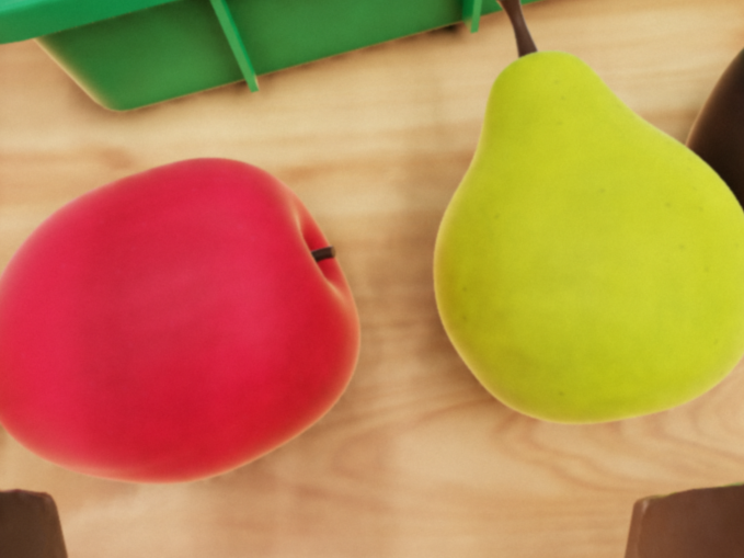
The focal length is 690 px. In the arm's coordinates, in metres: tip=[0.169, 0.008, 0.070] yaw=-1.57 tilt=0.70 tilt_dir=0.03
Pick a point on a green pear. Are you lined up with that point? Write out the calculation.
Green pear: pixel (568, 212)
Where the gripper would land if lowered straight down: (392, 501)
Error right in the picture ≈ 0.035 m
Error up in the picture ≈ 0.048 m
Picture right, in the arm's axes = (cos(yaw), sin(yaw)) = (cos(-1.57), sin(-1.57)) = (0.001, -1.000)
Picture up, in the arm's axes = (-sin(yaw), cos(yaw)) = (1.000, 0.001)
Move = error right · picture right + error up · picture up = 0.035 · (0.001, -1.000) + 0.048 · (1.000, 0.001) = (0.048, -0.035) m
Target = tip + move = (0.169, 0.008) + (0.048, -0.035) = (0.217, -0.027) m
Distance to move = √(0.048² + (-0.035)²) = 0.059 m
Lined up (within 0.02 m)? 0.059 ≥ 0.02, so no
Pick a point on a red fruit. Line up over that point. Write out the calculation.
Red fruit: pixel (153, 334)
Where the gripper would land if lowered straight down: (392, 501)
Error right in the picture ≈ -0.039 m
Error up in the picture ≈ 0.027 m
Picture right, in the arm's axes = (cos(yaw), sin(yaw)) = (cos(-1.57), sin(-1.57)) = (0.001, -1.000)
Picture up, in the arm's axes = (-sin(yaw), cos(yaw)) = (1.000, 0.001)
Move = error right · picture right + error up · picture up = -0.039 · (0.001, -1.000) + 0.027 · (1.000, 0.001) = (0.027, 0.039) m
Target = tip + move = (0.169, 0.008) + (0.027, 0.039) = (0.196, 0.047) m
Distance to move = √(0.027² + 0.039²) = 0.047 m
Lined up to begin with (within 0.02 m)? 0.047 ≥ 0.02, so no
